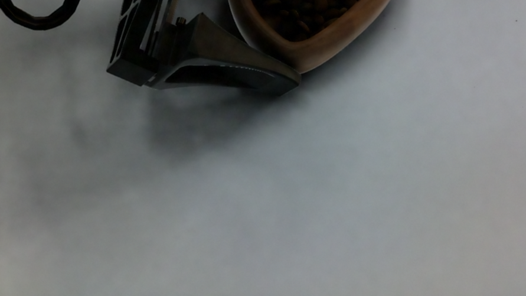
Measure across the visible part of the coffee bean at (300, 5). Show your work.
True size ≈ 1.6 cm
Edge pixels: (289, 1), (315, 10)
Apparent size = √((315 - 289)² + (10 - 1)²) = 28 px
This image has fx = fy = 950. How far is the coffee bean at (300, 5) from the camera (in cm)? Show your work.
Depth = focal length × true size / apparent size = 950 × 1.6 / 28 = 54.3 cm
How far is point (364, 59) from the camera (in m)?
0.52
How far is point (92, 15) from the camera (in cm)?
53.2
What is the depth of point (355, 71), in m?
0.51
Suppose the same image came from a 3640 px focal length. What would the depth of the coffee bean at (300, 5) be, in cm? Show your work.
Depth = focal length × true size / apparent size = 3640 × 1.6 / 28 = 208.0 cm
